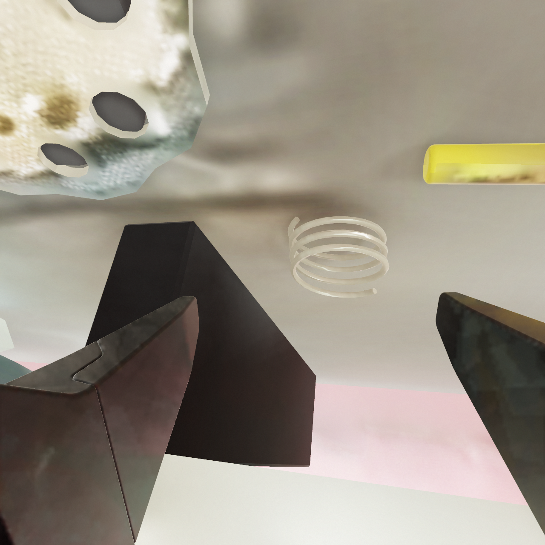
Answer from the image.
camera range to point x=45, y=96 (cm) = 10
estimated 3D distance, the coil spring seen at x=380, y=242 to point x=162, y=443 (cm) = 11
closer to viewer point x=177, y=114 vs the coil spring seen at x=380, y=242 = point x=177, y=114
